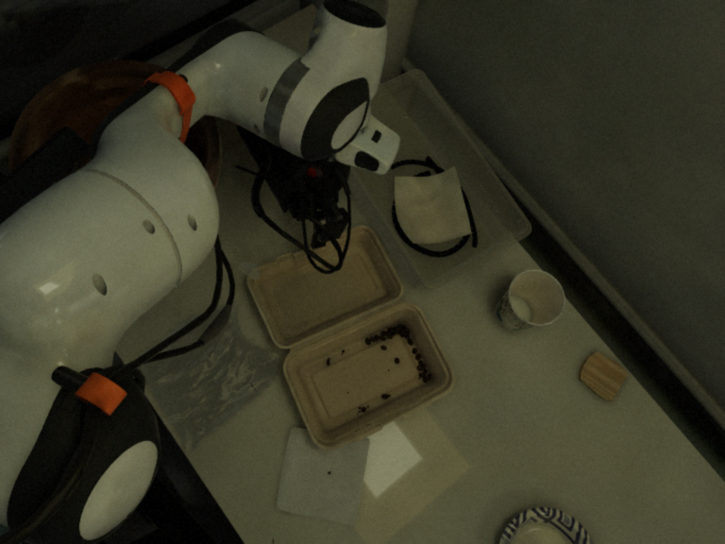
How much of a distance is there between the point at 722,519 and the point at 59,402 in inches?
39.19

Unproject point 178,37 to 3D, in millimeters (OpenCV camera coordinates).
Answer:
(-330, -422, 1056)

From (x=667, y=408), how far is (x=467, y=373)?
0.488 meters

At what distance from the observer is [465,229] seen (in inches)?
39.81

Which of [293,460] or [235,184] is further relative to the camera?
[235,184]

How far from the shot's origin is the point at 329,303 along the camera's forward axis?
96.0 cm

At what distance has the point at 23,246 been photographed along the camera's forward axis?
0.355 m

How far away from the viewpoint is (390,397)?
93.6 centimetres

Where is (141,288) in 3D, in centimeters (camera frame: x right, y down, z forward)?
(-15.1, 1.1, 39.9)

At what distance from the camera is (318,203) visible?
80.4 cm

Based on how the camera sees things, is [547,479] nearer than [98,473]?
No

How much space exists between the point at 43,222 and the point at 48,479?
15.5cm

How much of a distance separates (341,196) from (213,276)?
25.8 cm

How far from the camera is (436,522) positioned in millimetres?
890

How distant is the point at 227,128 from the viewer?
41.45 inches

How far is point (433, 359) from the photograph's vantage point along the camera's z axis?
93.6cm

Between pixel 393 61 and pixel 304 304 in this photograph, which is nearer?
pixel 304 304
